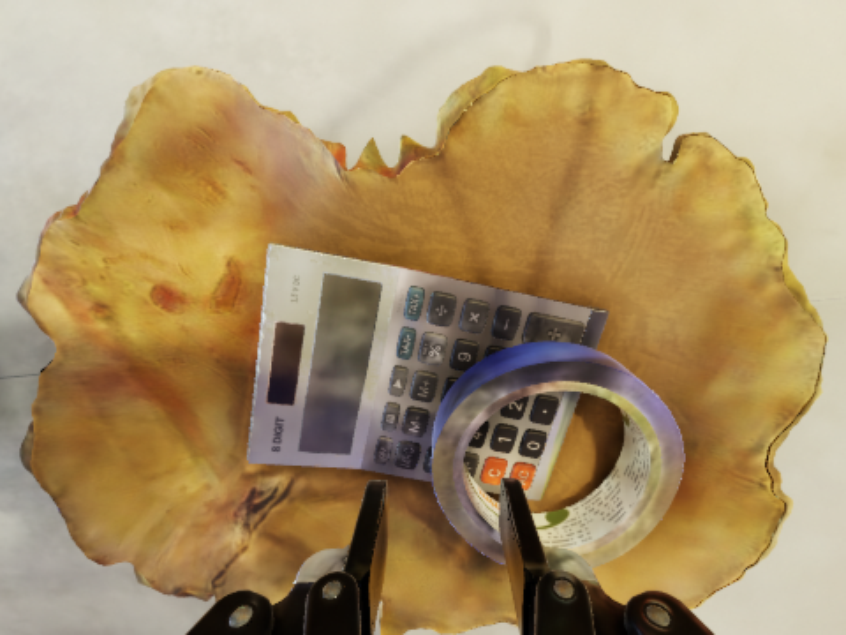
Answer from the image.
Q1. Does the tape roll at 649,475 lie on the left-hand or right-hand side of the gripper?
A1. right

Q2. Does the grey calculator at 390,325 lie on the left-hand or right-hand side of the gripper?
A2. left

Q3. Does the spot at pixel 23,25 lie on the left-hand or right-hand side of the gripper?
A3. left

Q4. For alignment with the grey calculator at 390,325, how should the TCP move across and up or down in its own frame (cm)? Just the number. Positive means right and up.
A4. [-2.2, 5.5]

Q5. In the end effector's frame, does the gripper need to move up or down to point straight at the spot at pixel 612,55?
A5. up

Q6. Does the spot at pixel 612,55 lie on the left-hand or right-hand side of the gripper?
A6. right

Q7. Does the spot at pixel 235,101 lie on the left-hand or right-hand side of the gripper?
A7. left

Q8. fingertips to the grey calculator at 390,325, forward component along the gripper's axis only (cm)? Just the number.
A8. 4.0

